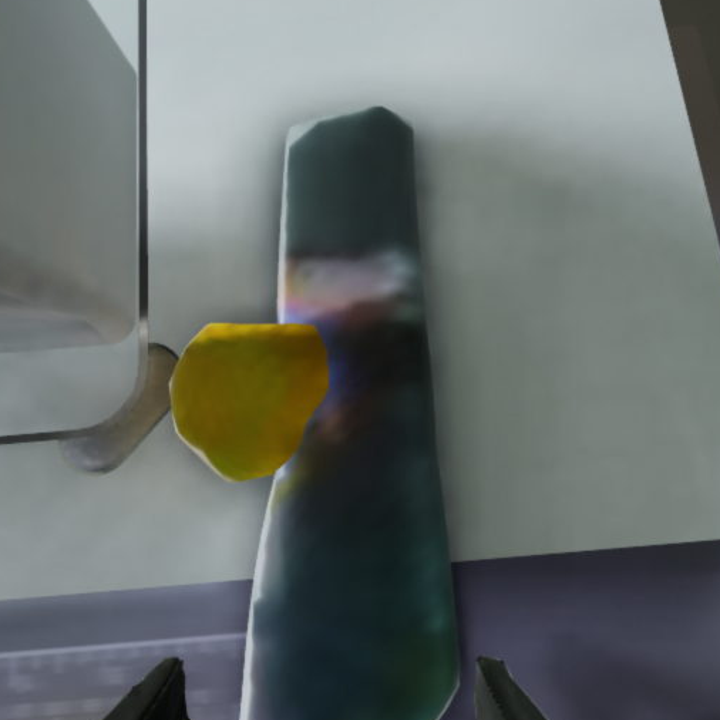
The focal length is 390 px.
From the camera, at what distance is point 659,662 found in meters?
0.110

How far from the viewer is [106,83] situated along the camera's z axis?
115 mm

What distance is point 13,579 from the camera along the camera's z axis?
112 mm

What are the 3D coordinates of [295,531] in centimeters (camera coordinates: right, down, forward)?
(-1.8, 4.6, 10.5)

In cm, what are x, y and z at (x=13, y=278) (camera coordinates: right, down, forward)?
(-7.5, -1.8, 8.1)

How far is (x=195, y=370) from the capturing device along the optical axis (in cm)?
10.7

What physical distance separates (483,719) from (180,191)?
0.160 m

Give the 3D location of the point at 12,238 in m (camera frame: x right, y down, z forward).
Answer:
(-0.073, -0.025, 0.078)

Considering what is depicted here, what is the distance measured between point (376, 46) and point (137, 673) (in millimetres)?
213

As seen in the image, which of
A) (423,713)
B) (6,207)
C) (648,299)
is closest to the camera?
(6,207)

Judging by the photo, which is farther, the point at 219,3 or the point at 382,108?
the point at 219,3

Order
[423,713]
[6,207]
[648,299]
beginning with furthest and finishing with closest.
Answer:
[648,299] → [423,713] → [6,207]

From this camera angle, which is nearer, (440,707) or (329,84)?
(440,707)

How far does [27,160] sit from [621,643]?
0.192 meters

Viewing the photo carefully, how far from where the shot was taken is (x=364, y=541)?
104 millimetres

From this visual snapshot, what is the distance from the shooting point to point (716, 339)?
12.3 centimetres

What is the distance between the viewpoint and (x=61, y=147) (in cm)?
9.4

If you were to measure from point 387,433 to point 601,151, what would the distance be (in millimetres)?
118

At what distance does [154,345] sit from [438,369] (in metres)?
0.090

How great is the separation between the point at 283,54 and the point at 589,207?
0.387 feet

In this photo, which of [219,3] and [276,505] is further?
[219,3]

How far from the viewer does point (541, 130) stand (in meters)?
0.132

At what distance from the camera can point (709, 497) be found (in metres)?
0.116
